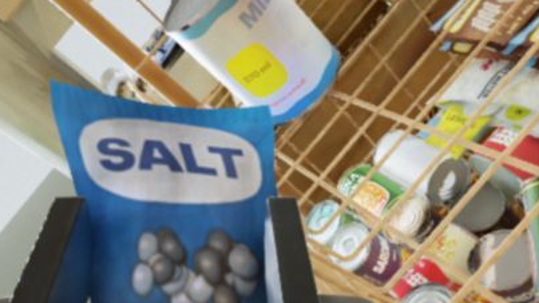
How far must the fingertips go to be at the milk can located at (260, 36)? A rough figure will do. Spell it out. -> Twenty-two centimetres.
